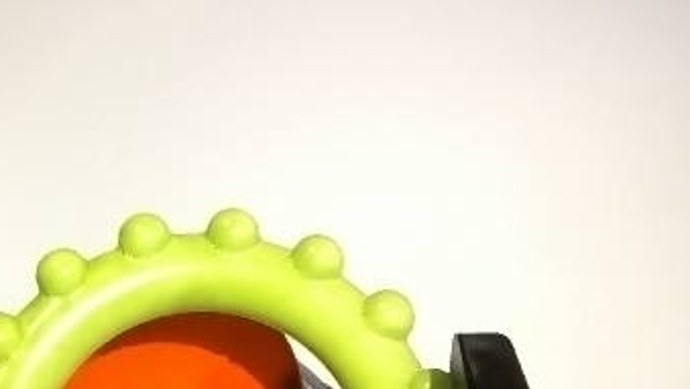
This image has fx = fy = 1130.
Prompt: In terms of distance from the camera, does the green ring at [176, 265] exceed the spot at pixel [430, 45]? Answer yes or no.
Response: no

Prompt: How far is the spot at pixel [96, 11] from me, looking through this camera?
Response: 42.5 cm

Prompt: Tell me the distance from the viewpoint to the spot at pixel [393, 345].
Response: 14.5 cm

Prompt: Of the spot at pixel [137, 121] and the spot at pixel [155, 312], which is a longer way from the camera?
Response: the spot at pixel [137, 121]

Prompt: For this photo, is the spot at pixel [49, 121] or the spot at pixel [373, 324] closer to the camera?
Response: the spot at pixel [373, 324]

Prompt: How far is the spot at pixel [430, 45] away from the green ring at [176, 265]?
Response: 29.9 cm

